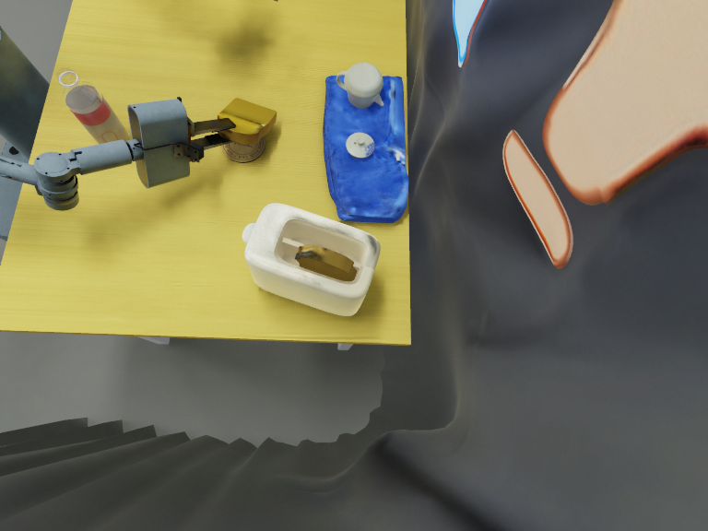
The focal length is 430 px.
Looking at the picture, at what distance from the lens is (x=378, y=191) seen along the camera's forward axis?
0.90 m

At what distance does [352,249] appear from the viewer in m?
0.78

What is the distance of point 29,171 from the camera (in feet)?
2.26

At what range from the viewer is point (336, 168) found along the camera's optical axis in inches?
36.48

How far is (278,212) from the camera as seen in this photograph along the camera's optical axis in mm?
741

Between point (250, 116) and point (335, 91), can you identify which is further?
point (335, 91)

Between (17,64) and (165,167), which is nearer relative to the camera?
(165,167)

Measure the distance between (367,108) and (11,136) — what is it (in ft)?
2.78

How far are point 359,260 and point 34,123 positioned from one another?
0.85m

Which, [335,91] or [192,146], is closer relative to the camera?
[192,146]

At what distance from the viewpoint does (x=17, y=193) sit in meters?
1.28

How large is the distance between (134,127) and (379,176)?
47.1 centimetres

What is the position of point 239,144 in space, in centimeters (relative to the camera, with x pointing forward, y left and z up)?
(94.9, 25.3, 26.7)

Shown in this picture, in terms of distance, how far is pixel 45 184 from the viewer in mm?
683

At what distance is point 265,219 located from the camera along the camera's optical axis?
2.411ft

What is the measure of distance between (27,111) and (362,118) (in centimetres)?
75.9

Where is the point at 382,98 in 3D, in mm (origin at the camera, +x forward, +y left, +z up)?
(980, -64, 381)
